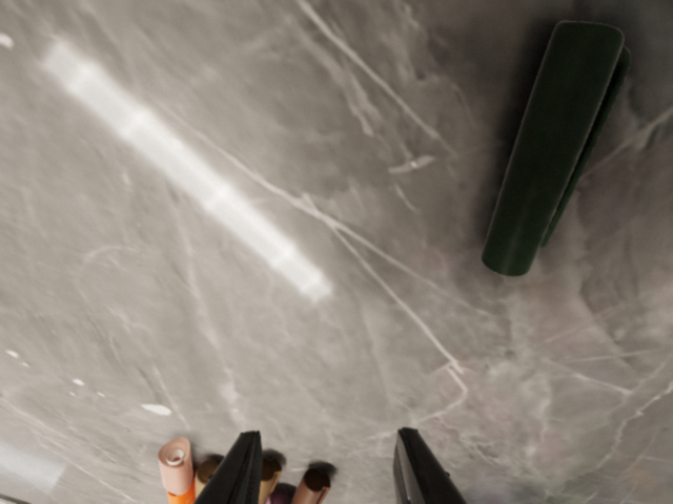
<question>Which is the more distant of pixel (616, 170) and pixel (514, 421)?
a. pixel (616, 170)
b. pixel (514, 421)</question>
<answer>b.</answer>
<question>Give me the range from the camera to the brown pen cap at (310, 486).
a. 0.188 metres
b. 0.297 metres
c. 0.118 metres</question>
<answer>a.</answer>
<question>between pixel (236, 347) and pixel (276, 105) which is further from camera
a. pixel (236, 347)
b. pixel (276, 105)</question>
<answer>a.</answer>
<question>Compare the depth of the green pen cap at (536, 164) and pixel (194, 449). Which is farther?
a. pixel (194, 449)
b. the green pen cap at (536, 164)</question>
<answer>a.</answer>
